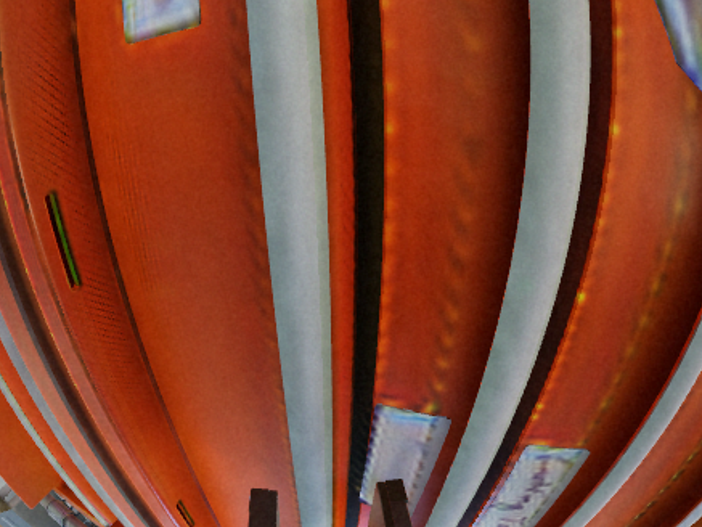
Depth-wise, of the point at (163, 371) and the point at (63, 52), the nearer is the point at (63, 52).
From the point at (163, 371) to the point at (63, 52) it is 12.4 cm.
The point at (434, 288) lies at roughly 8.7 cm from the camera.
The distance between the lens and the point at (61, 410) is 14.2 cm.
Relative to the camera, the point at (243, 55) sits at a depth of 7.5 cm.
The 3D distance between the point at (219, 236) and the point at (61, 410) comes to 13.7 cm.
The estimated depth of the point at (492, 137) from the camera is 6.9 cm.
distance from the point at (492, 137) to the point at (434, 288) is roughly 3.5 cm
